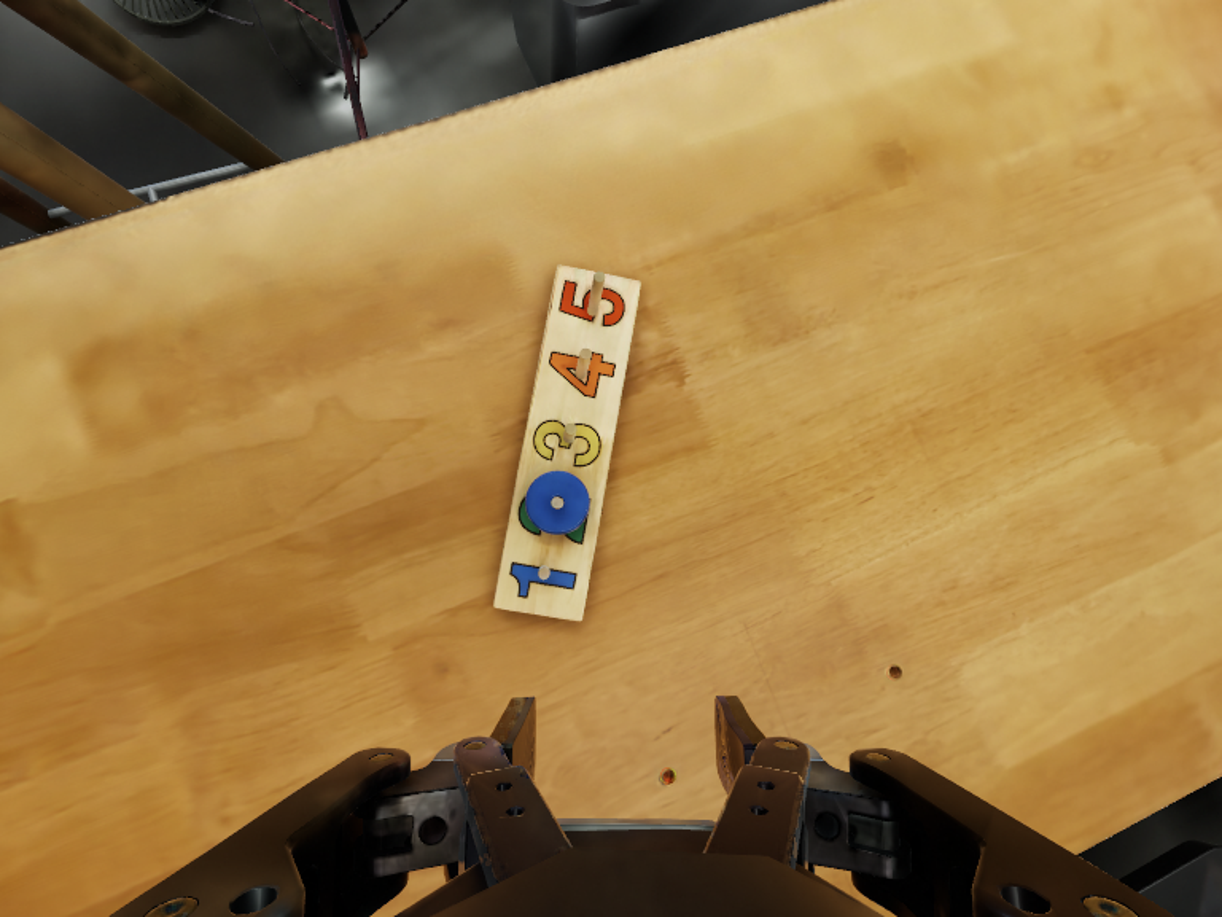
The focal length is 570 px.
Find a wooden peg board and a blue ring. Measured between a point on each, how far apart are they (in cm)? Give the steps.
Wooden peg board: pixel (567, 358), depth ≈ 35.4 cm
Blue ring: pixel (533, 507), depth ≈ 33.2 cm
Difference in the image plane ≈ 9.2 cm
Depth difference = 35.4 - 33.2 = 2.2 cm
Straight-line distance = √(difference in the image plane² + depth difference²) = √(9.2² + 2.2²) = 9.5 cm
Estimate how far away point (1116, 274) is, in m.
0.410
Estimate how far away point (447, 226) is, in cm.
36.7
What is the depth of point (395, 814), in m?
0.115
